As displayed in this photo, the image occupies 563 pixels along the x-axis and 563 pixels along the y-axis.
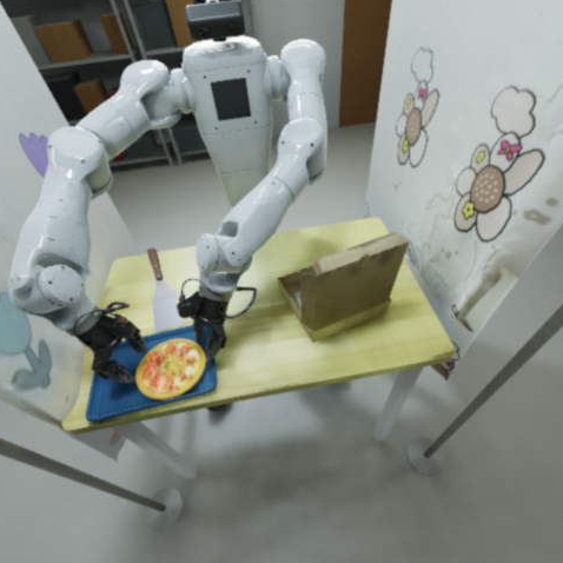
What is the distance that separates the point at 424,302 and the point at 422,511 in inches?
33.36

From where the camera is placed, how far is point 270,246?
1074 mm

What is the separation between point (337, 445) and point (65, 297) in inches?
45.42

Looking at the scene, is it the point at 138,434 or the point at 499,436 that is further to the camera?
the point at 499,436

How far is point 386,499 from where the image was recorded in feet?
3.465

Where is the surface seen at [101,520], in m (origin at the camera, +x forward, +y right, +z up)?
(1.103, -0.716, -0.962)

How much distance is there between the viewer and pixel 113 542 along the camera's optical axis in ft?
3.427

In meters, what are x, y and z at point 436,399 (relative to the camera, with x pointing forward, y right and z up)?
(1.329, 0.735, -0.567)

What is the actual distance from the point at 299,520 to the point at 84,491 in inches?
36.20

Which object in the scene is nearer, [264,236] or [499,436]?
[264,236]

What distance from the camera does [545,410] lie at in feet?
4.082

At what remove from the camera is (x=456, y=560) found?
35.67 inches

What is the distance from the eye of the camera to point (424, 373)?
1431mm

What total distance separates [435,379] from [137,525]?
144.6 centimetres

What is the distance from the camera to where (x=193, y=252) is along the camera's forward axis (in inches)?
42.93

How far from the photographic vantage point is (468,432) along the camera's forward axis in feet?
3.962

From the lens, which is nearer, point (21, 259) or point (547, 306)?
point (21, 259)
